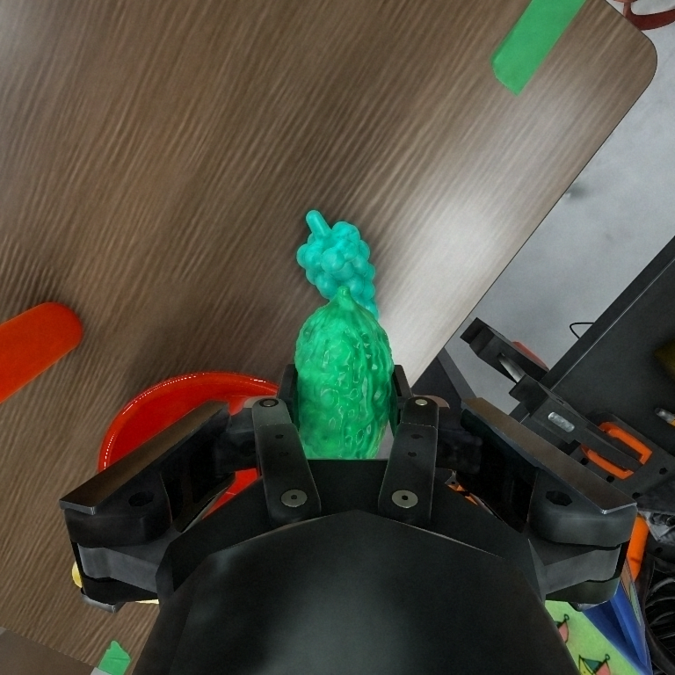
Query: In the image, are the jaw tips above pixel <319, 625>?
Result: yes
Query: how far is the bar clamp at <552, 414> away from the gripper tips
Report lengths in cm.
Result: ~13.9 cm
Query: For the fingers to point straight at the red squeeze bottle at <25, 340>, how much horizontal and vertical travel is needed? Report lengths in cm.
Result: left: 17.7 cm and up: 0.4 cm
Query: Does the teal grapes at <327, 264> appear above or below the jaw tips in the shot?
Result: above
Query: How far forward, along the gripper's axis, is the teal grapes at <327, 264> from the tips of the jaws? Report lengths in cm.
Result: ~5.1 cm
